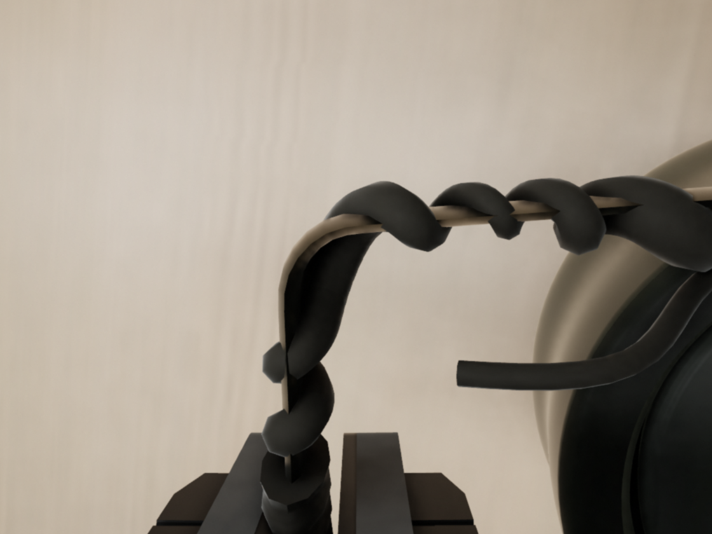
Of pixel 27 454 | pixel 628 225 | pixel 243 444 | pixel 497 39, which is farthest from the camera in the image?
pixel 27 454

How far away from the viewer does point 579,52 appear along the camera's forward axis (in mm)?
163

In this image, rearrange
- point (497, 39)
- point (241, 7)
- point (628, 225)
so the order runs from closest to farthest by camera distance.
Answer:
point (628, 225) < point (497, 39) < point (241, 7)

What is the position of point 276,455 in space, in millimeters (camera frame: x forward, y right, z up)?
(63, -8, -19)

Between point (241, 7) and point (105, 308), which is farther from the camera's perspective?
point (105, 308)

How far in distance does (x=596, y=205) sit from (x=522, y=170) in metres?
0.12

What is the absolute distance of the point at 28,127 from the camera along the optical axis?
23.1 centimetres

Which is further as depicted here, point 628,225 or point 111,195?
point 111,195

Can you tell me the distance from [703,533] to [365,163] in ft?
0.45

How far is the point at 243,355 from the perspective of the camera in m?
0.21

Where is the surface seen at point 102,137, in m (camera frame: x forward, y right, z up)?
(0.221, -0.088, 0.045)

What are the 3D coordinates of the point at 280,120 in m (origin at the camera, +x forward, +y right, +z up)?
(0.196, -0.023, 0.046)

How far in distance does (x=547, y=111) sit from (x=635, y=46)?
2.6 cm

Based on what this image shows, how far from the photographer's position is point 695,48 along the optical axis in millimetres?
153

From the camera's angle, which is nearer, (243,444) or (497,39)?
(497,39)

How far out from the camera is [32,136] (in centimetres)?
23.1

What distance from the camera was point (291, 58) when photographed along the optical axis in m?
0.19

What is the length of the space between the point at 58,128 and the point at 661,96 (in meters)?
0.20

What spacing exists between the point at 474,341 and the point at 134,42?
0.486ft

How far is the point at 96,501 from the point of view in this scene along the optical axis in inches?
9.64

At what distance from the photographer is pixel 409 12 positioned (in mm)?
177

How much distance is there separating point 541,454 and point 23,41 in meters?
0.22

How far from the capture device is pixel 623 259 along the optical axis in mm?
88
